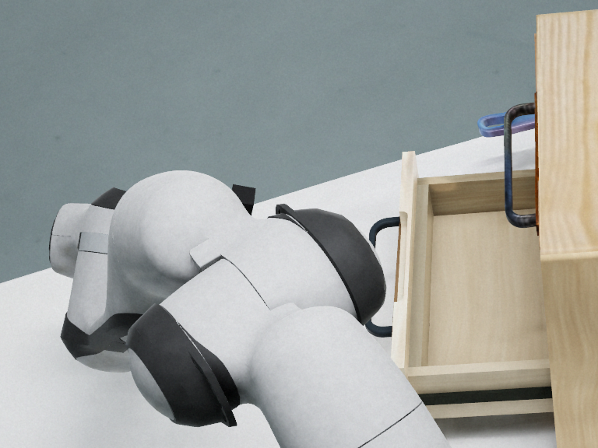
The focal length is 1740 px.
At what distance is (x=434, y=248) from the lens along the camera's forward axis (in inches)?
77.32

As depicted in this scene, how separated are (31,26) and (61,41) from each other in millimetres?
94

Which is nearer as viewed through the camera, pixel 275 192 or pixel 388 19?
pixel 275 192

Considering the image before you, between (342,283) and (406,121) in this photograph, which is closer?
(342,283)

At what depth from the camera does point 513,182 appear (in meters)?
1.948

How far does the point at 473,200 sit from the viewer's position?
1.974 metres

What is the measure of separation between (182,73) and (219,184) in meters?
2.090

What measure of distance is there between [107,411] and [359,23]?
1685mm

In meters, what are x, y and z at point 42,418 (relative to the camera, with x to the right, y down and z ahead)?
(-0.292, 0.221, 1.983)

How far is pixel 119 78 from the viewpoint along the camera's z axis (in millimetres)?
3513

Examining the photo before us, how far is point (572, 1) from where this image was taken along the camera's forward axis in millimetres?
3442

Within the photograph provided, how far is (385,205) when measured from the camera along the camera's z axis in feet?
6.944

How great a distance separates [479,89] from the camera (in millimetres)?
3315

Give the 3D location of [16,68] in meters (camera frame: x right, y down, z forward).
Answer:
(-0.581, -0.321, 3.591)

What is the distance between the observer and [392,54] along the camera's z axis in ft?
11.234

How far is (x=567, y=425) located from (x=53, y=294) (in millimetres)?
671

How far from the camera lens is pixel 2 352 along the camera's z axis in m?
2.061

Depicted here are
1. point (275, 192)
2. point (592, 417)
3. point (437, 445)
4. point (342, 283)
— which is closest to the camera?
point (437, 445)

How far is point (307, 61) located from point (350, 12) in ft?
0.531

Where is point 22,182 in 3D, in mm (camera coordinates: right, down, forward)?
(-533, -80, 3356)

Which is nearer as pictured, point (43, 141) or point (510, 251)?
point (510, 251)

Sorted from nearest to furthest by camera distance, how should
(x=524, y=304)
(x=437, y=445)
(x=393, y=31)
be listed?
(x=437, y=445)
(x=524, y=304)
(x=393, y=31)

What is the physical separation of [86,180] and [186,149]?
200mm
